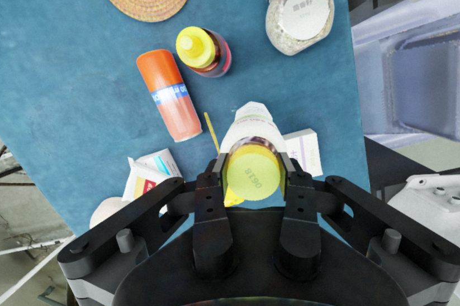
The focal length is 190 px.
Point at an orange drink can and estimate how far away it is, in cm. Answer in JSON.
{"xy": [172, 108], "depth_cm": 31.0}
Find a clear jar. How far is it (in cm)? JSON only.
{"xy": [297, 25], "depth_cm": 25.8}
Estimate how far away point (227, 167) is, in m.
0.144
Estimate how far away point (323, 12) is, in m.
0.252
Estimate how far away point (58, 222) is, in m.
1.381
